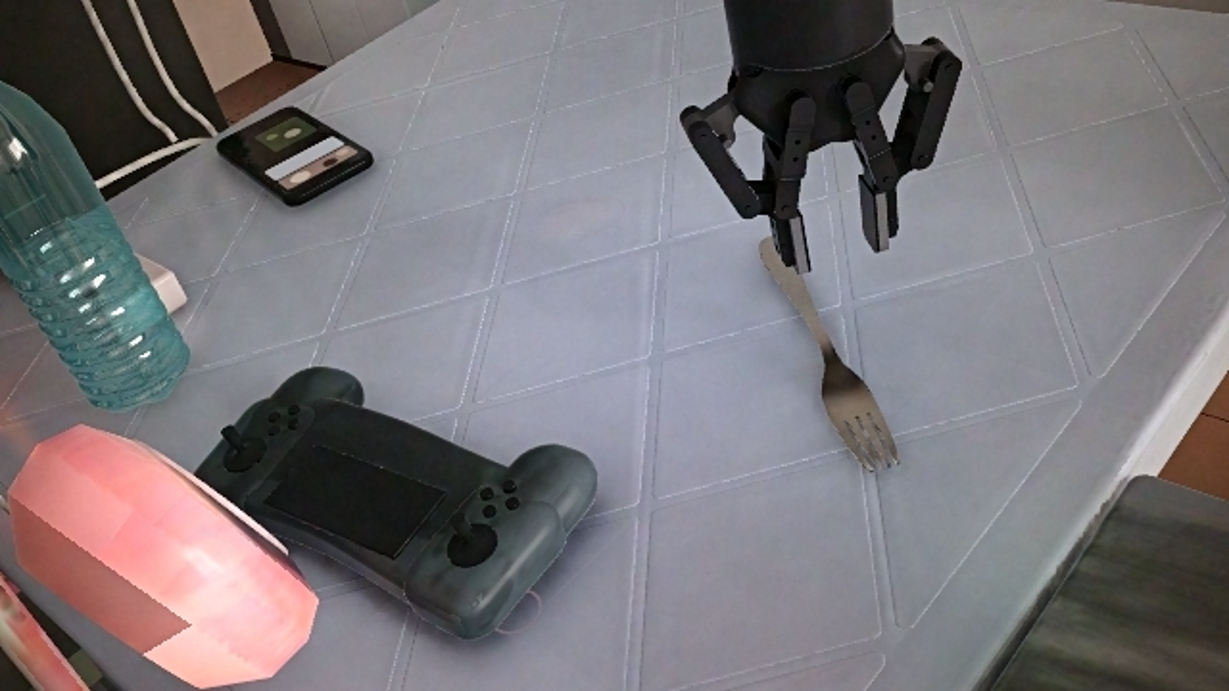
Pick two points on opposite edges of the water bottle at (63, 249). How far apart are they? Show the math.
Real span ≈ 6.7 cm
Edge pixels: (9, 281), (116, 220)
Span in pixels = √((116 − 9)² + (281 − 220)²) = 123 px
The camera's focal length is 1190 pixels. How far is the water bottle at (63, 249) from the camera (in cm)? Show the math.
Distance from the camera = focal length × real span ÷ span in pixels = 1190 × 6.7 ÷ 123 = 64.8 cm
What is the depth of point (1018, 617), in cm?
49.0
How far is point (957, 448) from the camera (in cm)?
56.6
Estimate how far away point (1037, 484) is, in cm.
53.9
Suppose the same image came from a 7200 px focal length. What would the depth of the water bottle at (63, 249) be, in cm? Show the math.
Distance from the camera = focal length × real span ÷ span in pixels = 7200 × 6.7 ÷ 123 = 392.2 cm
